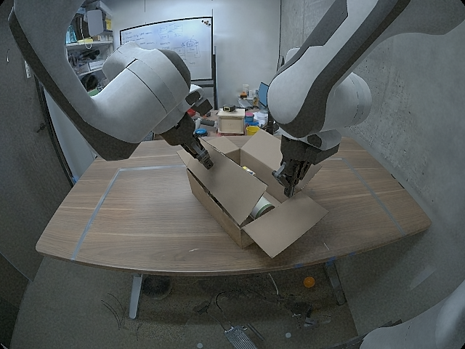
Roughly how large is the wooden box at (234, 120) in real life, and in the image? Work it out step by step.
Actual span ≈ 14.4 cm
Edges: (218, 120), (244, 121)
Span in the image = √((244 − 218)² + (121 − 120)²) = 26 px
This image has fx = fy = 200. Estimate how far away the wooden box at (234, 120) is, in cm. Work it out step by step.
Depth = focal length × actual span / span in the image = 200 × 14.4 / 26 = 110.8 cm
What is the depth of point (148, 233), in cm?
51.8
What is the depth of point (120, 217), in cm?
55.9
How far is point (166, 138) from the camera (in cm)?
38.3
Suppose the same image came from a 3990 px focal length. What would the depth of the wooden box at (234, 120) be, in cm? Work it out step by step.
Depth = focal length × actual span / span in the image = 3990 × 14.4 / 26 = 2209.8 cm
